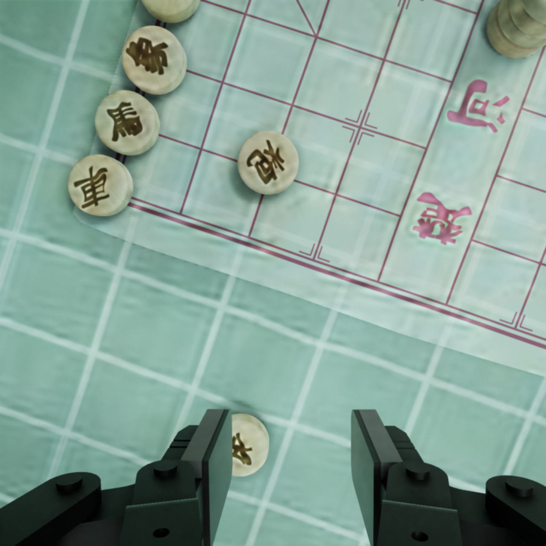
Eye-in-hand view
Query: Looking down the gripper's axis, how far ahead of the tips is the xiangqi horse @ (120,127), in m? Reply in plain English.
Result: The axial distance from the jaws to the xiangqi horse @ (120,127) is 0.062 metres.
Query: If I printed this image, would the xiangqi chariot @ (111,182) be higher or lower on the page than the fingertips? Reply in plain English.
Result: The xiangqi chariot @ (111,182) is higher in the image.
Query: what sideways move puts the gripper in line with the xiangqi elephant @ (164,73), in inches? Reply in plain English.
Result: Relative to the jaws, the side-to-side position of the xiangqi elephant @ (164,73) is 2.0 inches left.
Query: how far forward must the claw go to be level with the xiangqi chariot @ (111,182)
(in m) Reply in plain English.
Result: The along-axis distance from the fingertips to the xiangqi chariot @ (111,182) works out to 0.062 metres.
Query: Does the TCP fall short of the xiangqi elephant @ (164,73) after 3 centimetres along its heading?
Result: yes
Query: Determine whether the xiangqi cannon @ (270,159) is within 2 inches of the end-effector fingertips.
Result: no
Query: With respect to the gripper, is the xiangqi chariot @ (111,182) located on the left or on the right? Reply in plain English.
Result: In this image, the xiangqi chariot @ (111,182) sits on the gripper's left.
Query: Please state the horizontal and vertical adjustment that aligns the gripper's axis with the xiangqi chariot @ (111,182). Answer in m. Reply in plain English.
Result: The alignment correction needed for the xiangqi chariot @ (111,182) in the gripper's frame is 0.074 metres left and 0.083 metres up.
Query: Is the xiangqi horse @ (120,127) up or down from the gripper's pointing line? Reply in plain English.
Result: For pointing at the xiangqi horse @ (120,127), the required vertical shift in the gripper frame is up.
